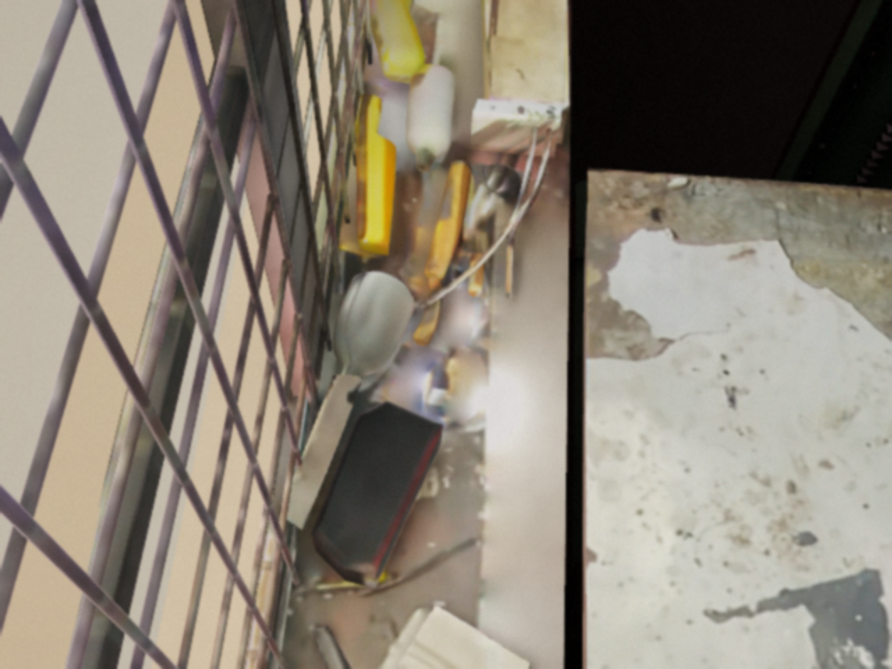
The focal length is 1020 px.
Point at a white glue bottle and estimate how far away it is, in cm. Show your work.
Position in the image: (432, 88)
Opposite edges: (407, 116), (451, 120)
Apparent size = √((451 − 407)² + (120 − 116)²) = 44 px
Actual size ≈ 3.2 cm
Distance = focal length × actual size ÷ apparent size = 1020 × 3.2 ÷ 44 = 74.2 cm
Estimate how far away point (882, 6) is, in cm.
82.6
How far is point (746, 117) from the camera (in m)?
1.693
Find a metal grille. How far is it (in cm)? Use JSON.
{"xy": [70, 268], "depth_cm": 21.5}
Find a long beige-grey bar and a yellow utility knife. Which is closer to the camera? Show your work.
Long beige-grey bar: pixel (340, 395), depth ≈ 59.8 cm
Yellow utility knife: pixel (374, 165), depth ≈ 71.3 cm
Depths: 59.8 < 71.3
Closer: long beige-grey bar
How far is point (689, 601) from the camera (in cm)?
52.4
